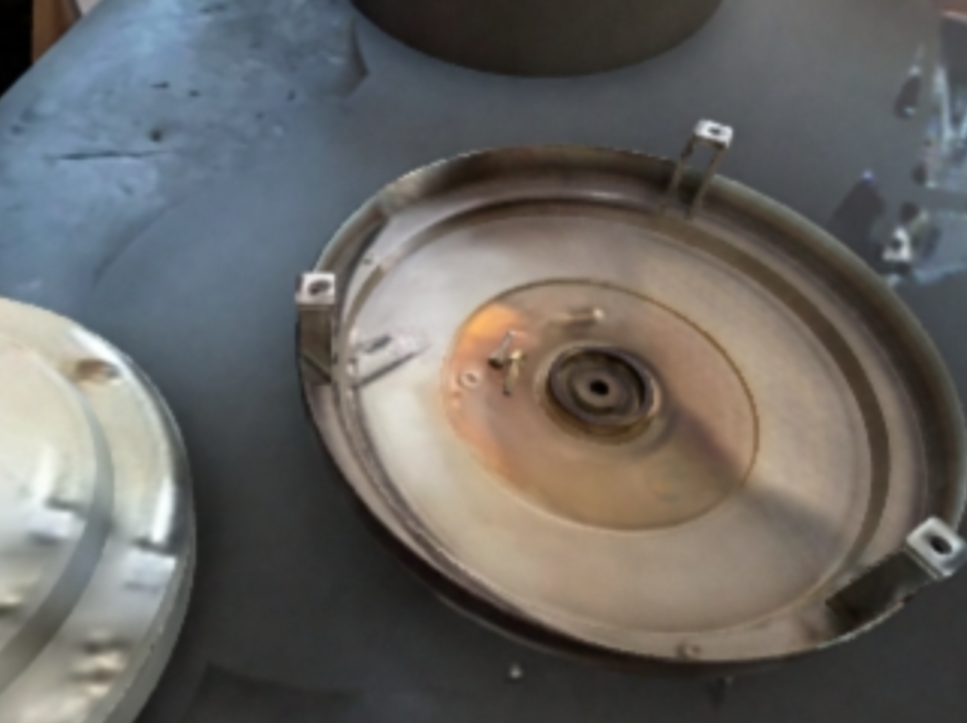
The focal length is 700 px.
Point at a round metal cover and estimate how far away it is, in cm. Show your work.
Position in the image: (748, 528)
Edge pixels: (316, 450), (948, 369)
Span in the image = √((948 - 316)² + (450 - 369)²) = 637 px
Actual span ≈ 20.7 cm
Depth = focal length × actual span / span in the image = 700 × 20.7 / 637 = 22.7 cm
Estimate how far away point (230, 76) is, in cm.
33.5
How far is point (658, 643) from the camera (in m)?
0.181
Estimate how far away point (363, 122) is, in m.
0.322
